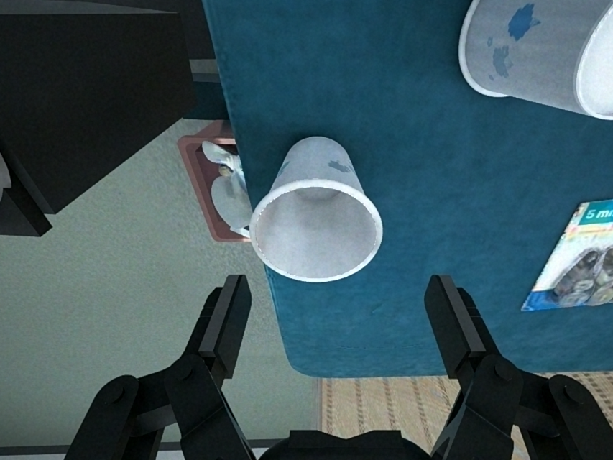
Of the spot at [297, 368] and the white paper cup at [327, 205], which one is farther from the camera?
The spot at [297, 368] is further.
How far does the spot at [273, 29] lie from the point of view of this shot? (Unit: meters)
0.160 m or so.
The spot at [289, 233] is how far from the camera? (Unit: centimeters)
19.0 cm.
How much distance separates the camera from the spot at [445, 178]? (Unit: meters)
It's about 0.214 m away.
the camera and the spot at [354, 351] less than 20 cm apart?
No.
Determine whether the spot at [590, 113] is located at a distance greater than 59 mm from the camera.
Yes.
